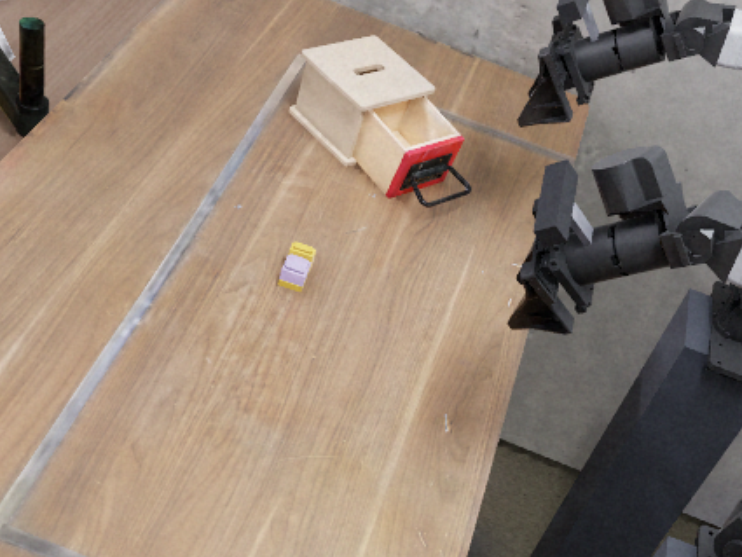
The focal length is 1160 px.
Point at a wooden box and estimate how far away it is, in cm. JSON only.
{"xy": [336, 98], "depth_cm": 172.1}
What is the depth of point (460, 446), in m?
1.407
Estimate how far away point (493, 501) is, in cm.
255.4
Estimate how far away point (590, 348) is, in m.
2.427
